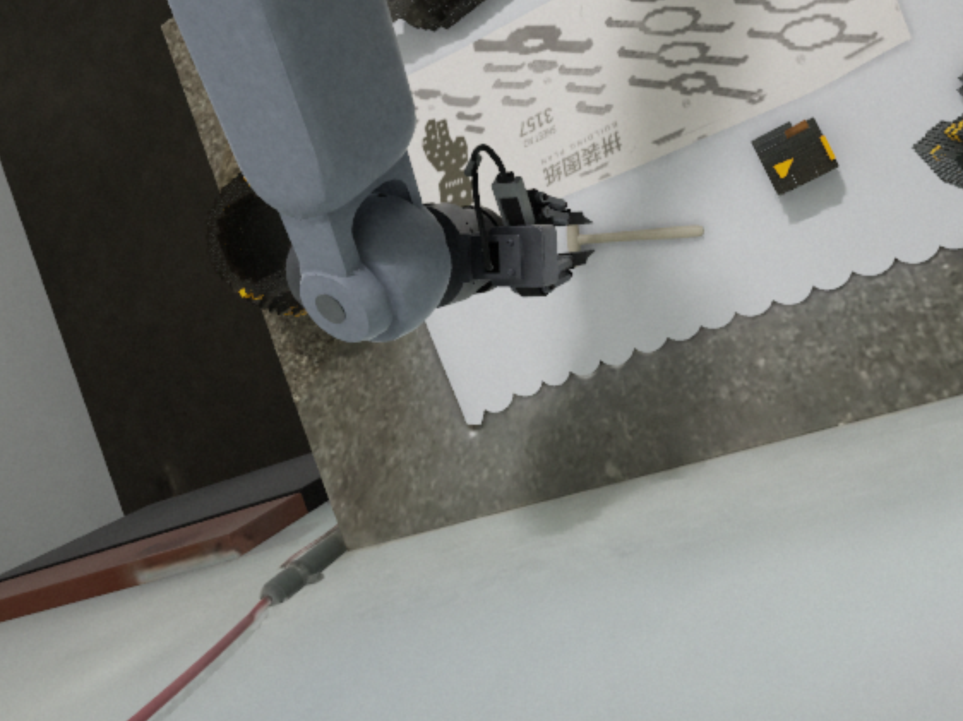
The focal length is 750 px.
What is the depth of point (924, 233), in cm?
66.2
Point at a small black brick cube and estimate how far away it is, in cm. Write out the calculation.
Position in the image: (804, 165)
Edges: (781, 125), (809, 181)
Size in pixels = √((809 - 781)² + (181 - 125)²) = 63 px
Actual size ≈ 5.8 cm
Distance = focal length · actual size / size in pixels = 750 · 5.8 / 63 = 69.0 cm
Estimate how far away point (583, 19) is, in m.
0.74
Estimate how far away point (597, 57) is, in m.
0.74
